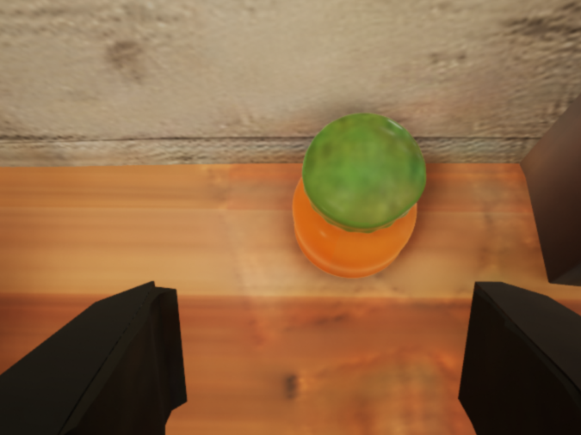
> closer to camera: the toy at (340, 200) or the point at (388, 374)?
It's the toy at (340, 200).
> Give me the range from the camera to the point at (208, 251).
Approximately 16.6 centimetres.
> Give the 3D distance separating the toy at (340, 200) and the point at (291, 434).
They're about 7.1 centimetres apart.
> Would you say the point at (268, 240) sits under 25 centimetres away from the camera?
yep
